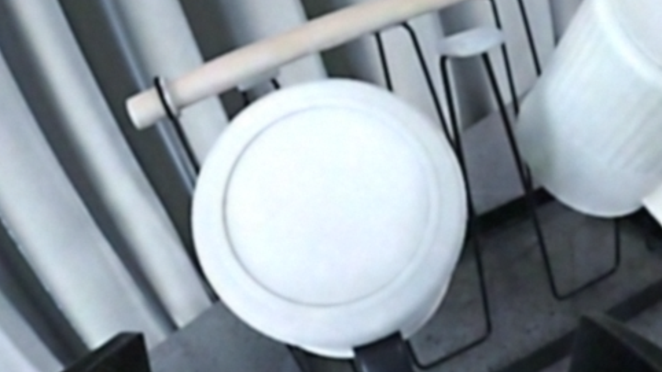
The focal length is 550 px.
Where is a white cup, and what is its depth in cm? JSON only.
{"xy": [326, 243], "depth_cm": 16.4}
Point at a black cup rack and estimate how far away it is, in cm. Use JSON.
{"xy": [334, 32], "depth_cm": 21.2}
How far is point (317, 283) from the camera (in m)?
0.162
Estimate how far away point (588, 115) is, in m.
0.202
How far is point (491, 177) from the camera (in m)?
0.432
